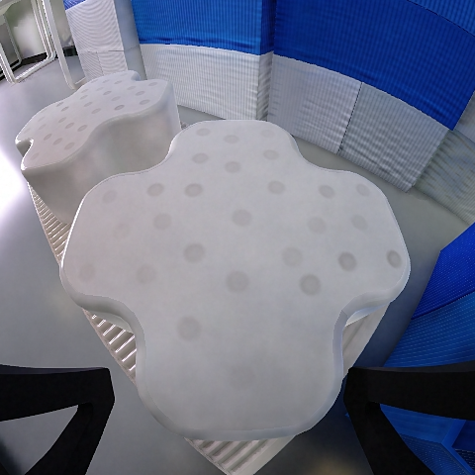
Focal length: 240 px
(1) Fingers closer to the spot at pixel (280,90) or the spot at pixel (463,327)?
Solution: The spot at pixel (463,327)
(2) left/right + up/down from the gripper's centerline to the spot at pixel (451,93)
Spell it out.
Solution: Right: three hundred three millimetres, up: two hundred fifty-one millimetres
(3) How far does the hand have to reach forward to get level with the spot at pixel (451,93)? Spell it out.
Solution: One hundred three millimetres
